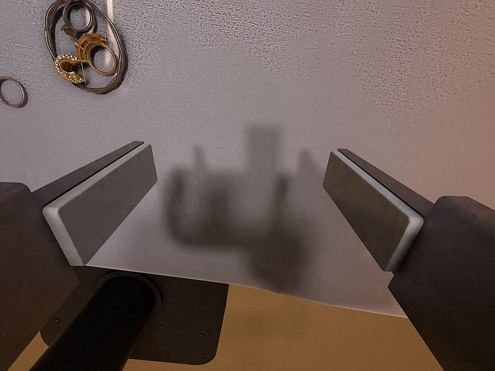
1. Measure the sideways offset of the gold ring located at (86, 43) from the jaws. A rough figure will do.
Left by 10 cm.
2. Measure the sideways offset of the gold beaded earring located at (65, 58) from the jaws. A rough figure will do.
Left by 12 cm.
3. Measure the sideways offset of the twisted bangle located at (115, 32) from the jaws. A rough figure will do.
Left by 8 cm.
4. Measure the sideways offset of the silver ring located at (77, 35) from the jaws. A rough figure will do.
Left by 11 cm.
